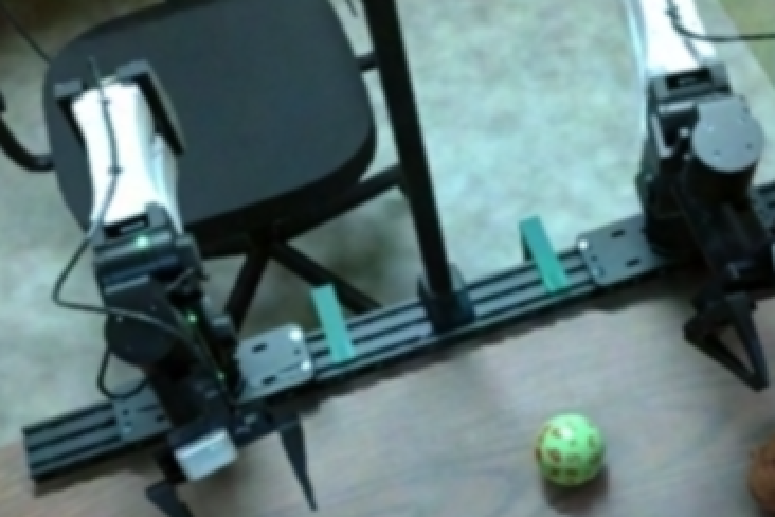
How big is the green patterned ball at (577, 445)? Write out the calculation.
True size ≈ 6.5 cm
Edge pixels: (537, 465), (600, 434)
Size in pixels = √((600 - 537)² + (465 - 434)²) = 70 px
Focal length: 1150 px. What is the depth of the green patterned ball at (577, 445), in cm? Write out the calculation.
Depth = focal length · true size / size in pixels = 1150 · 6.5 / 70 = 106.8 cm
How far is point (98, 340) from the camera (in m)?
2.124
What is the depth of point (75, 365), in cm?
210.2
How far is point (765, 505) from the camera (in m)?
1.040
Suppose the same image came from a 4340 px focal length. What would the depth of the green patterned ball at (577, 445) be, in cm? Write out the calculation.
Depth = focal length · true size / size in pixels = 4340 · 6.5 / 70 = 403.0 cm
